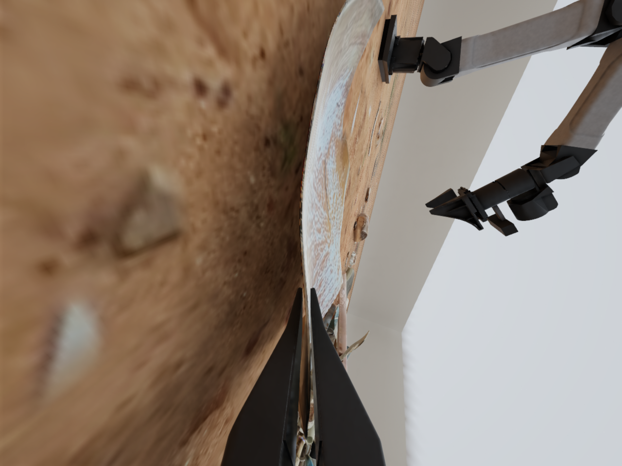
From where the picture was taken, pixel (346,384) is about 3.2 in away.
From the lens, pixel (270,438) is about 2.7 in away.
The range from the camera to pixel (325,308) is 8.3 in.
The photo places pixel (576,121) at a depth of 15.2 in.
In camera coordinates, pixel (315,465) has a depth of 34.5 in.
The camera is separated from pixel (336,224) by 10.4 in.
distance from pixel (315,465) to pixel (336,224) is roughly 48.6 in
